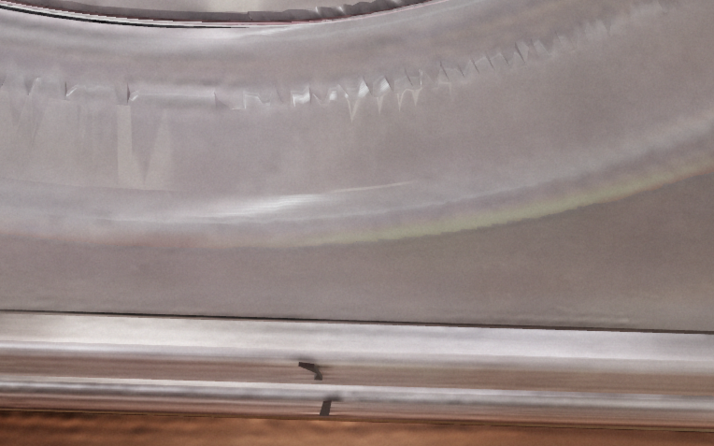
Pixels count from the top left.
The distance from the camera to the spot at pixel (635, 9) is 19 centimeters.
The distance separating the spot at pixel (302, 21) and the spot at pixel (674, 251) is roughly 8 centimeters.
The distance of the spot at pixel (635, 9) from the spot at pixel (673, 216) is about 4 centimeters.
